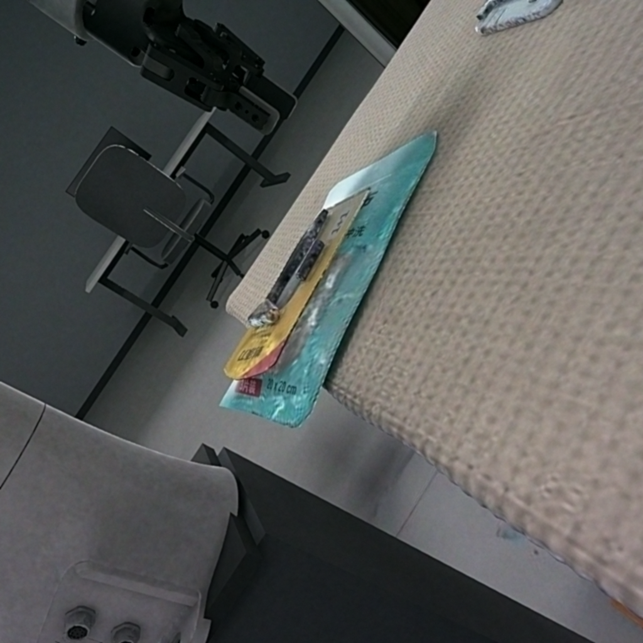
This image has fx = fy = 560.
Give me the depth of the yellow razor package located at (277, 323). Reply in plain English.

The range from the camera to the yellow razor package located at (277, 323) is 0.459 metres.

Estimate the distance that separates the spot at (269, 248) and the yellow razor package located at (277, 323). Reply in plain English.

The straight-line distance between the spot at (269, 248) and the yellow razor package located at (277, 323) is 0.261 metres.

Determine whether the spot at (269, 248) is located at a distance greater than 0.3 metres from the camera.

Yes

